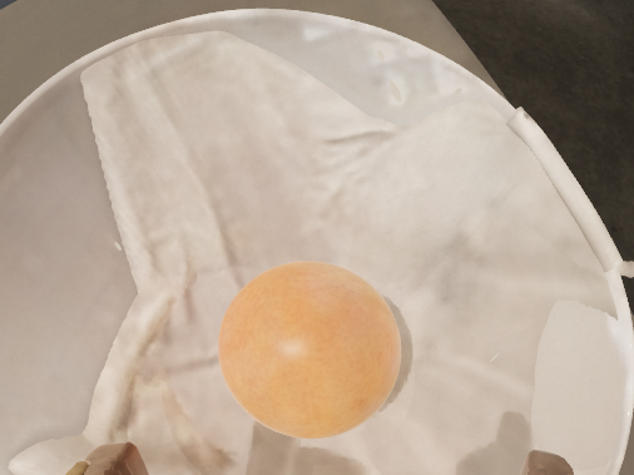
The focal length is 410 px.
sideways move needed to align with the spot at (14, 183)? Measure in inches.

5.5 in to the left, more or less.

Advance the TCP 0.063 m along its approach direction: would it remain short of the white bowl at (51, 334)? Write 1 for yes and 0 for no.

0

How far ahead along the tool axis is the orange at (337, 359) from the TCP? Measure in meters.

About 0.039 m along the axis.

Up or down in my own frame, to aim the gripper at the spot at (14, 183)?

Shift up.

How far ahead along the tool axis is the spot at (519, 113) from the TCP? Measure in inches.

Approximately 3.9 in.

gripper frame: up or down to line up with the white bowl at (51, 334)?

You'd move up.

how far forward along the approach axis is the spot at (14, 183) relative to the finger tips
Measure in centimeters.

Something like 3.2 cm.

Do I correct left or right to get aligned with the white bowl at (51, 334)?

My answer: left.

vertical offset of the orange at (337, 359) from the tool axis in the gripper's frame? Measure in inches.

The gripper should go 0.9 in up.

